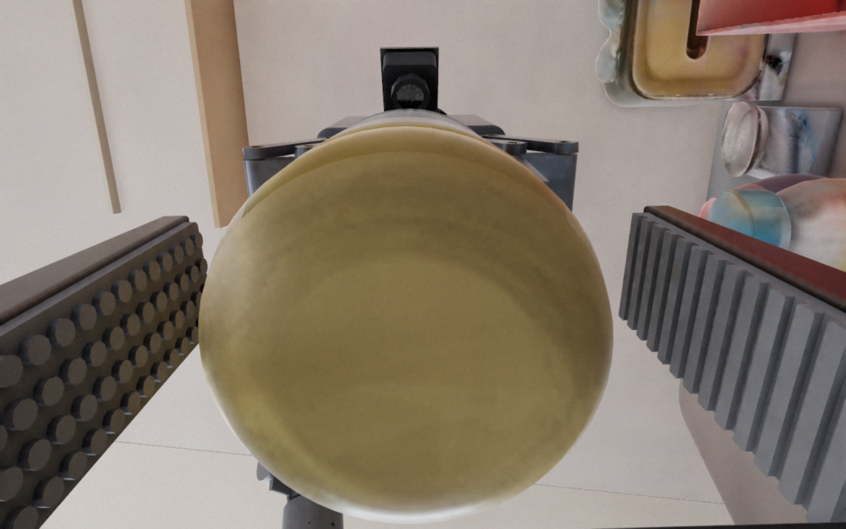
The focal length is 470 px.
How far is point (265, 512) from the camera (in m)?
0.91
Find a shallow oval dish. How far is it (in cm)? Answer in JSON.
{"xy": [739, 141], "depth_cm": 51.6}
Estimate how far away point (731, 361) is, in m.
0.06
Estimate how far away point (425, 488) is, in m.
0.07
